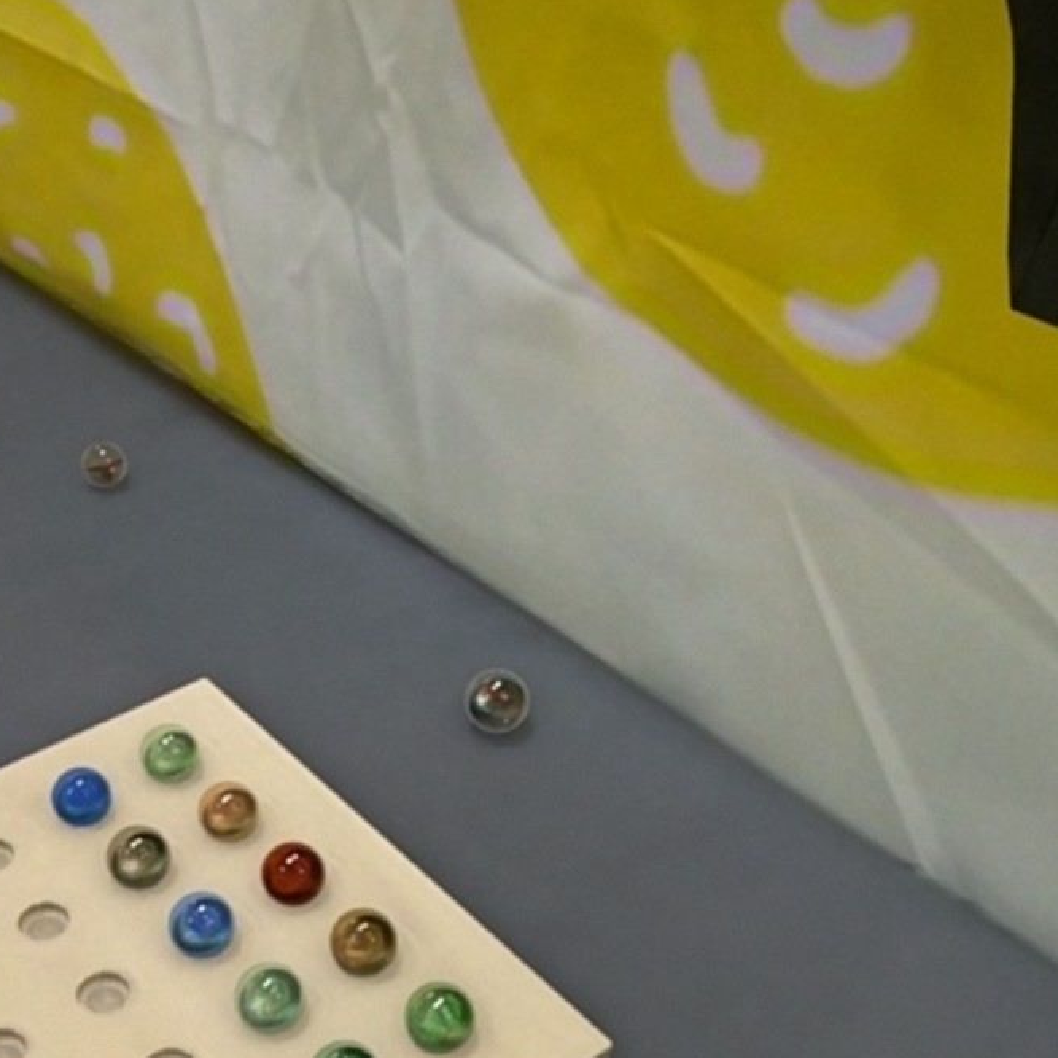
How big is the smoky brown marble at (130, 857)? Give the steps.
Physical span ≈ 1.4 cm
Opposite edges: (106, 857), (171, 857)
Apparent span = 171 - 106 = 65 px
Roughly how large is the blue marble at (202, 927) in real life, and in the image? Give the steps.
Physical span ≈ 1.4 cm
Opposite edges: (202, 890), (202, 959)
Apparent span = 959 - 890 = 69 px
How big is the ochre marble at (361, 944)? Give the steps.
Physical span ≈ 1.4 cm
Opposite edges: (339, 967), (388, 918)
Apparent span = √((388 - 339)² + (967 - 918)²) = 69 px
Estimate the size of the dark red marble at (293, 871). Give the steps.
Physical span ≈ 1.4 cm
Opposite edges: (293, 842), (293, 906)
Apparent span = 906 - 842 = 64 px
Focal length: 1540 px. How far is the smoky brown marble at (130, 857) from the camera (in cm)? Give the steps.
Depth = focal length × physical span / apparent span = 1540 × 1.4 / 65 = 33.2 cm
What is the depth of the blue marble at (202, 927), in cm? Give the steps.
Depth = focal length × physical span / apparent span = 1540 × 1.4 / 69 = 31.2 cm
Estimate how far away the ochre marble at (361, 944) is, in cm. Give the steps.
Depth = focal length × physical span / apparent span = 1540 × 1.4 / 69 = 31.2 cm
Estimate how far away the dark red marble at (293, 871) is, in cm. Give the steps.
Depth = focal length × physical span / apparent span = 1540 × 1.4 / 64 = 33.7 cm
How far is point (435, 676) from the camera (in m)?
0.410
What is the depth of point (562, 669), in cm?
41.4
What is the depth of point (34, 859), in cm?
34.3
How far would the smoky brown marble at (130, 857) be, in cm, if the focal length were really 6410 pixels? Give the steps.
Depth = focal length × physical span / apparent span = 6410 × 1.4 / 65 = 138.1 cm
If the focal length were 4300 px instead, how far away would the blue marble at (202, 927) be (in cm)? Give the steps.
Depth = focal length × physical span / apparent span = 4300 × 1.4 / 69 = 87.2 cm
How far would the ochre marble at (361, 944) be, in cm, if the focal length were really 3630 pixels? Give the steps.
Depth = focal length × physical span / apparent span = 3630 × 1.4 / 69 = 73.7 cm
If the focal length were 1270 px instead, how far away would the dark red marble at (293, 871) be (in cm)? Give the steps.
Depth = focal length × physical span / apparent span = 1270 × 1.4 / 64 = 27.8 cm
